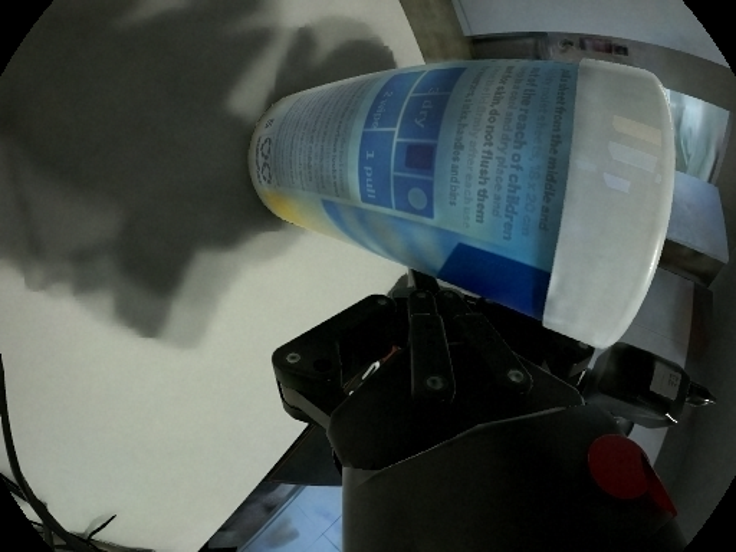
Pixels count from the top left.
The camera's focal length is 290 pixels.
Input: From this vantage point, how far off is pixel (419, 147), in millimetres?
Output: approximately 83 mm
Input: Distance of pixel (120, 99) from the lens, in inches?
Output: approximately 3.9 in
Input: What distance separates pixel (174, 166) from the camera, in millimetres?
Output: approximately 141 mm
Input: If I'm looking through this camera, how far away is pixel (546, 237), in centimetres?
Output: approximately 6.3 cm
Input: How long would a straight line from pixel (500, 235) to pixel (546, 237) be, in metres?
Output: approximately 0.014 m
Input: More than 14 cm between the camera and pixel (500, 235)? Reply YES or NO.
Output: NO
